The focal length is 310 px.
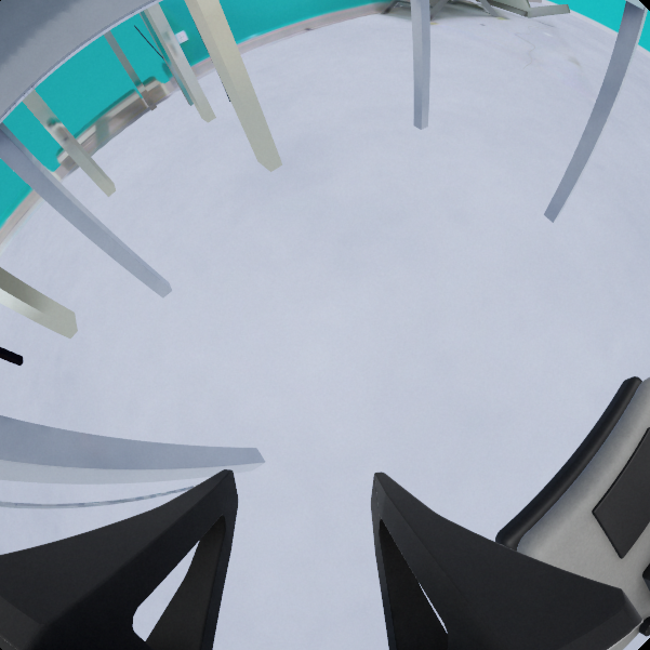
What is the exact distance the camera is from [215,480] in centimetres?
7.3

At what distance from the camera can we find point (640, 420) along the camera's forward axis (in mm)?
348

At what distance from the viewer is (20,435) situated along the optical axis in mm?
150

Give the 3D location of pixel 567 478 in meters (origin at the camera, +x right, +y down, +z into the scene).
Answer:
(0.460, 0.290, 0.419)

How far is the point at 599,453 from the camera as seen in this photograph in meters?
0.38

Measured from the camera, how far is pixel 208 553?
64 mm

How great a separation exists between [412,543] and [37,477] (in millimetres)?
292

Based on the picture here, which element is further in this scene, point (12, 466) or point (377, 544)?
point (12, 466)

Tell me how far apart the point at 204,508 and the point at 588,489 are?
0.60m

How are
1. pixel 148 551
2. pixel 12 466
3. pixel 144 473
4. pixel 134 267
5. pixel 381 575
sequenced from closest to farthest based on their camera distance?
pixel 148 551, pixel 381 575, pixel 12 466, pixel 144 473, pixel 134 267

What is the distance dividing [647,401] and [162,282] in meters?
1.21

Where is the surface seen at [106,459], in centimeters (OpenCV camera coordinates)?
(-21.2, 13.1, 23.4)

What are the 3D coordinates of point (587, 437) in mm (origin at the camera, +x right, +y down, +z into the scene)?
(548, 234, 461)

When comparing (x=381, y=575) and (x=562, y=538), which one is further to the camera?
(x=562, y=538)

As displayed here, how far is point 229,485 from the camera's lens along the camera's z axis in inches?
3.16

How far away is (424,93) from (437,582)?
1167mm

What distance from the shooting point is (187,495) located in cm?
6.0

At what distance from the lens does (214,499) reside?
67mm

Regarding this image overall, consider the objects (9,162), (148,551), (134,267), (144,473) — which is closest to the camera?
(148,551)

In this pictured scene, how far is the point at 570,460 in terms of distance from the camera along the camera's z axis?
454mm

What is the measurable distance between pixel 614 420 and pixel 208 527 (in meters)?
0.74

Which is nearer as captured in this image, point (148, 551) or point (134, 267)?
point (148, 551)

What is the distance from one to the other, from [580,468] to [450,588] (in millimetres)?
653
